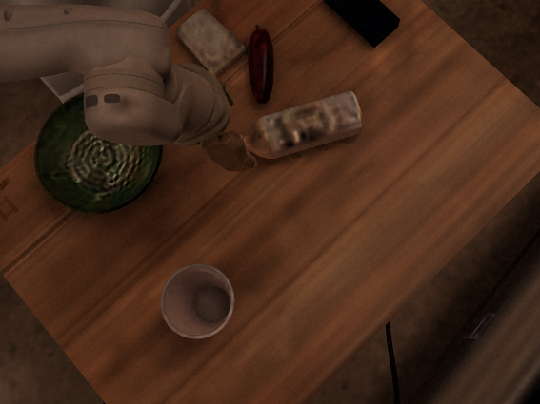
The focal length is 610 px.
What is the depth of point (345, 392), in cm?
131.9
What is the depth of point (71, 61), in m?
0.553
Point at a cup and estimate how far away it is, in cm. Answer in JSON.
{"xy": [198, 300], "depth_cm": 92.6}
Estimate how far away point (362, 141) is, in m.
0.986
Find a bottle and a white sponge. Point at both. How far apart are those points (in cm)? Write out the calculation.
Bottle: pixel (273, 130), depth ≈ 92.8 cm
White sponge: pixel (216, 45), depth ≈ 101.0 cm
Difference in the image plane ≈ 17.8 cm
Depth difference = 101.0 - 92.8 = 8.2 cm
Distance = sqrt(difference in the image plane^2 + depth difference^2) = sqrt(17.8^2 + 8.2^2) = 19.6 cm
